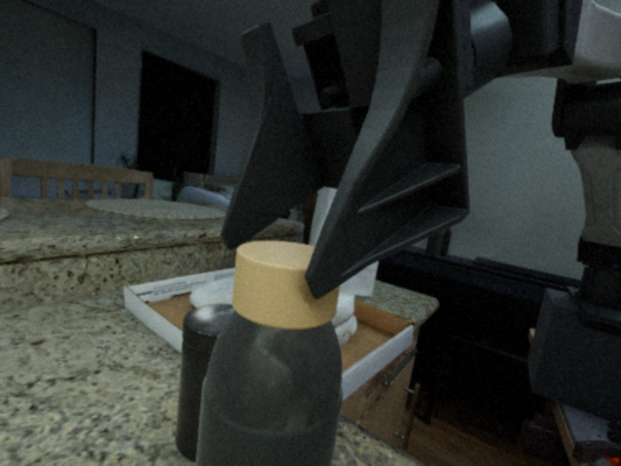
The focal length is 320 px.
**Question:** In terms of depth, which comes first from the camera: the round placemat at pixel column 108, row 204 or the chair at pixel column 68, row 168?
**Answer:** the round placemat

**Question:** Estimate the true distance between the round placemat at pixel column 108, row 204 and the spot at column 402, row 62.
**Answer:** about 100.6 cm

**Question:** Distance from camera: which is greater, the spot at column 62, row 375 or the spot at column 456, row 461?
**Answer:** the spot at column 456, row 461

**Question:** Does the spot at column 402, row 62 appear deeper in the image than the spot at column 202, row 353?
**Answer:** no

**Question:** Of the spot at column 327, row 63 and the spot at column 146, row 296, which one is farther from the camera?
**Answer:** the spot at column 146, row 296

